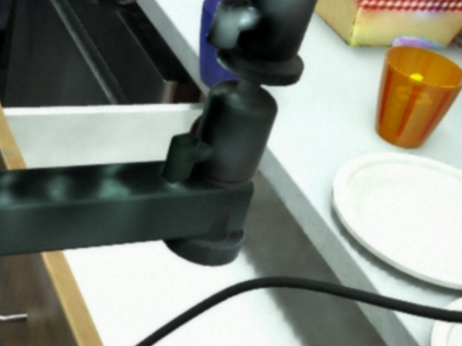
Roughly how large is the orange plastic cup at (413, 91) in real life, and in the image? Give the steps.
Real span ≈ 10.2 cm
Endpoints: (388, 142), (433, 52)
Span in the image = sqrt((433 - 388)^2 + (142 - 52)^2) = 101 px
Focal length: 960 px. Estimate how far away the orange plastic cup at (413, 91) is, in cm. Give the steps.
Depth = focal length * real span / span in the image = 960 * 10.2 / 101 = 97.0 cm
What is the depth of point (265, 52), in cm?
33.9
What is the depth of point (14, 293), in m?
0.82
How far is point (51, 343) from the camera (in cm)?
72.7
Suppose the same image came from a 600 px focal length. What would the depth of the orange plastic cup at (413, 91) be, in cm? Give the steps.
Depth = focal length * real span / span in the image = 600 * 10.2 / 101 = 60.6 cm
